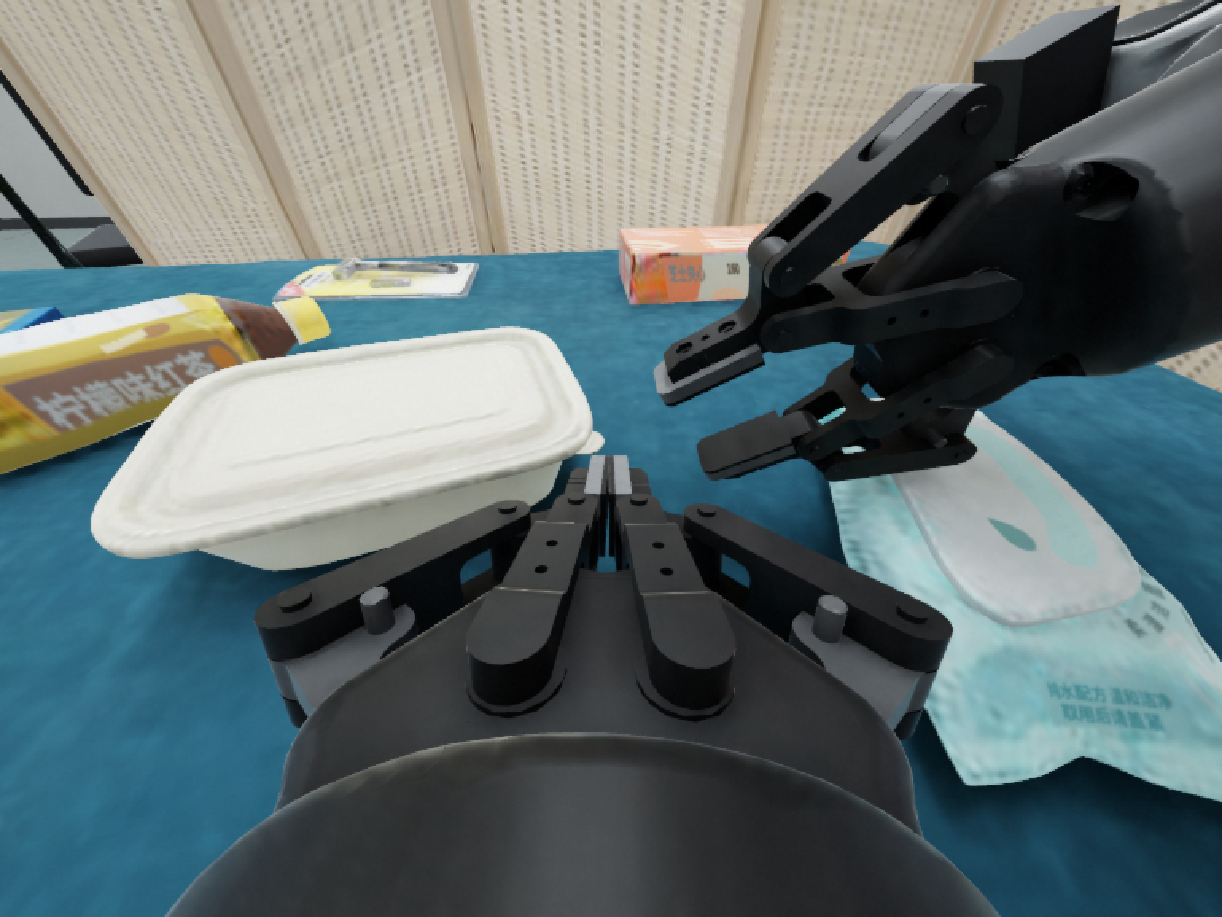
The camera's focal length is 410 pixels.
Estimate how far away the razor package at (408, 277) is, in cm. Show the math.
Real size: about 19.9 cm
Endpoints: (292, 279), (475, 276)
Size in pixels = sqrt((475 - 292)^2 + (279 - 276)^2) = 183 px
Depth = focal length * real size / size in pixels = 410 * 19.9 / 183 = 44.6 cm
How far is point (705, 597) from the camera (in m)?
0.066
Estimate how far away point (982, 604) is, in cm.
14.1
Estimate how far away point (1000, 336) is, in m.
0.133
